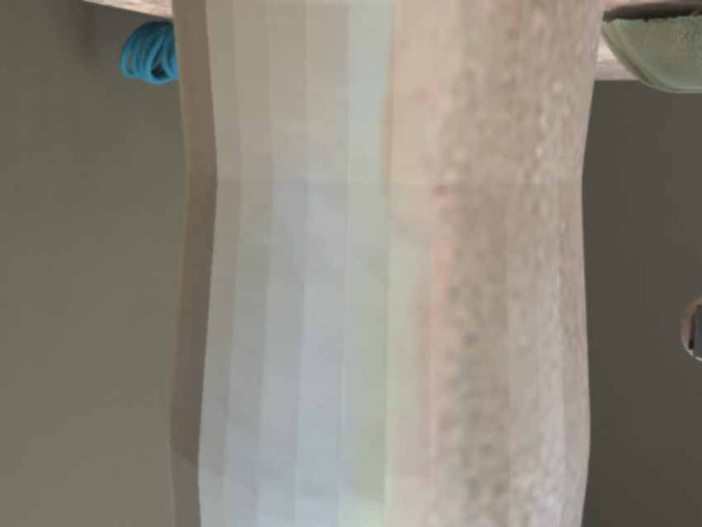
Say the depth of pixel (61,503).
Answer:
40.2 in
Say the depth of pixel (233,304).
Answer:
4.5 in
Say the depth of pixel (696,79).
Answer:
32.0 in
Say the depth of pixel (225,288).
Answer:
4.5 in
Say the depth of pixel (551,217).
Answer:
4.5 in
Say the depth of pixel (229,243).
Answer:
4.5 in
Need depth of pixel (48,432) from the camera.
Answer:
39.1 in
